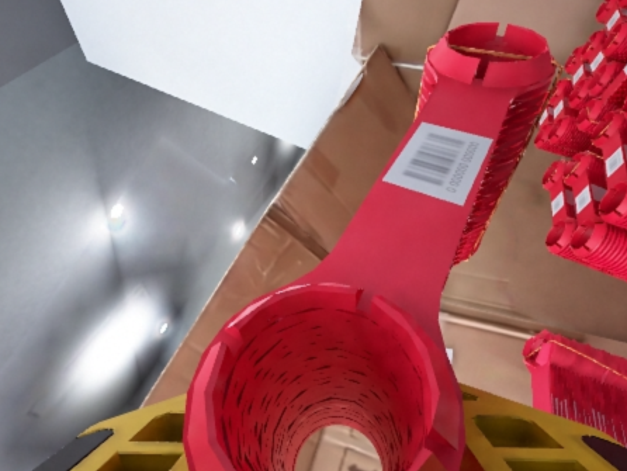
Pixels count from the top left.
Query: From the camera's viewpoint, is the point at column 608, row 23 closer in than the point at column 602, row 415?
Result: No
Query: what depth is the point at column 414, row 262 at
Roughly is fine.
Result: About 0.06 meters.
Query: Please report the distance between the lens and the point at column 506, row 466. Roughly is fine.
Result: Estimated at 0.05 meters.
Query: If I drew a straight line from the point at column 608, row 23 to the point at column 602, row 415, how long would it be? Roughly is fine.
Result: About 0.47 meters, straight-line.
